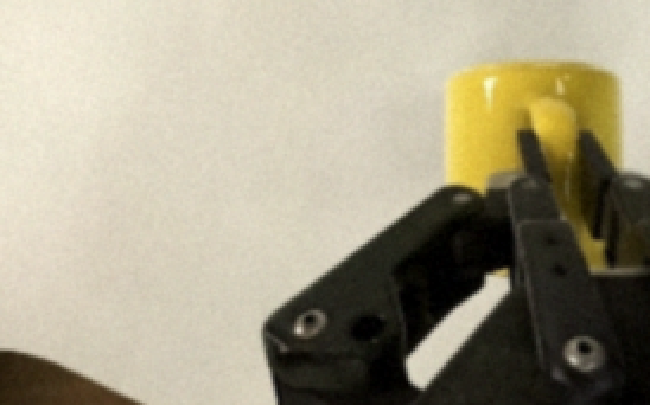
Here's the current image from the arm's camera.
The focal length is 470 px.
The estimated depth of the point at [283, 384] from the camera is 3.7 inches.
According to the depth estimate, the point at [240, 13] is 13.5 inches from the camera.
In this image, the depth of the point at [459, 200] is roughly 4.5 inches.
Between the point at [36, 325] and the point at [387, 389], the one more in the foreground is the point at [387, 389].
